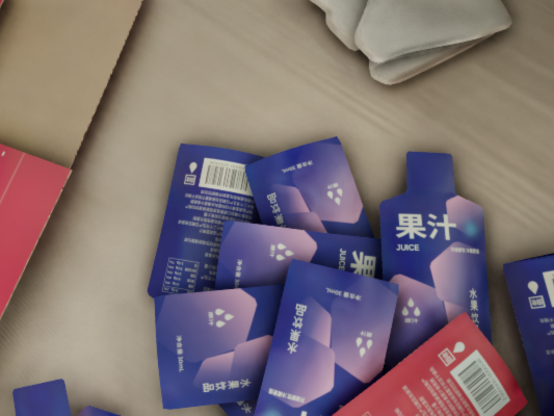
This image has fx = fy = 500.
Q: Is the spot at pixel [468, 209] less than 0.7 m out from the lens?
A: yes
Q: How much more distant than the spot at pixel [241, 371] is the spot at pixel [121, 124]? (Unit: m)
A: 0.071 m
Q: I want to know how far the spot at pixel [77, 187] is from the camera. (Unit: m)
A: 0.343 m
Q: Which object lies further away from the lens, the spot at pixel [446, 305] or the spot at pixel [79, 73]?
A: the spot at pixel [79, 73]
Q: Give me the depth of the spot at pixel [151, 165]. (Unit: m)
A: 0.341 m
